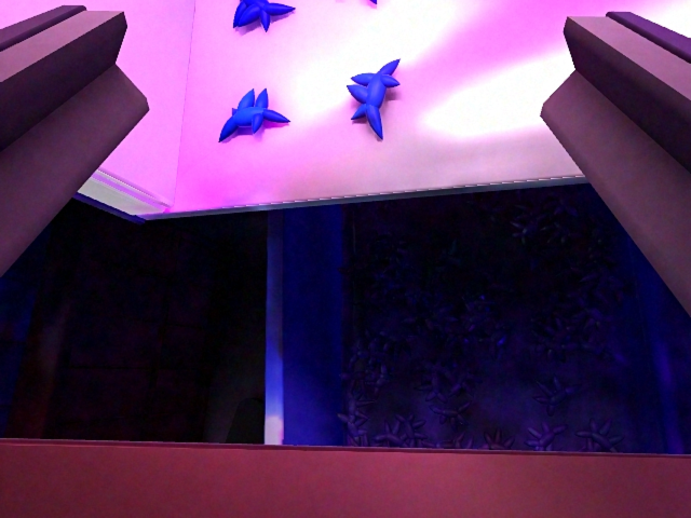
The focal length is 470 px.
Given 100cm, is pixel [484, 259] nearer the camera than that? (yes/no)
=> Yes.
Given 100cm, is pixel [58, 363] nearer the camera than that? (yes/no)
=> Yes.
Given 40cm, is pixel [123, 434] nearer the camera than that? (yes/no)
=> No.
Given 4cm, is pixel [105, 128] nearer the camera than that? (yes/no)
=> No.
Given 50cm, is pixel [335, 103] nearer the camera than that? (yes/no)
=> Yes.
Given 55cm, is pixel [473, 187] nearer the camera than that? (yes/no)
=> Yes.
